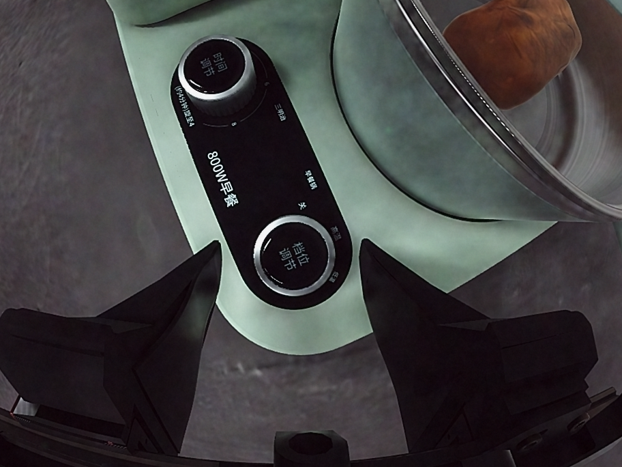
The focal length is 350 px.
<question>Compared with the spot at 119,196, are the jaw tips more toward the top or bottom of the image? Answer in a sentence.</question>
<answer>The jaw tips are closer to the bottom edge than the spot at 119,196.</answer>
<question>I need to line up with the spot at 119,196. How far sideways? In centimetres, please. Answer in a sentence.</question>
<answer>Lining my fingers up with the spot at 119,196 takes a sideways move of 11.0 cm left.</answer>
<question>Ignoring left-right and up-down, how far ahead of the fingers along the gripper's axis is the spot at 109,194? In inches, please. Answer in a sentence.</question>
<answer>The gripper's remaining advance to be level with the spot at 109,194 is 3.2 in.</answer>
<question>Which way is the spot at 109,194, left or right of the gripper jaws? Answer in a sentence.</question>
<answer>Relative to the end effector, the spot at 109,194 falls on the left.</answer>
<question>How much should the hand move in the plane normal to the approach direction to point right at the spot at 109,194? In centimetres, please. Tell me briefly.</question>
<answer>You'd move 11.8 cm left and 1.2 cm down.</answer>
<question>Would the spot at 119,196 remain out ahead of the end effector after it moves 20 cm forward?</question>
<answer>No.</answer>
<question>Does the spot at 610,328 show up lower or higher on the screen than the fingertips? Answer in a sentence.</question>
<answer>In the camera image, the spot at 610,328 appears lower than the fingertips.</answer>
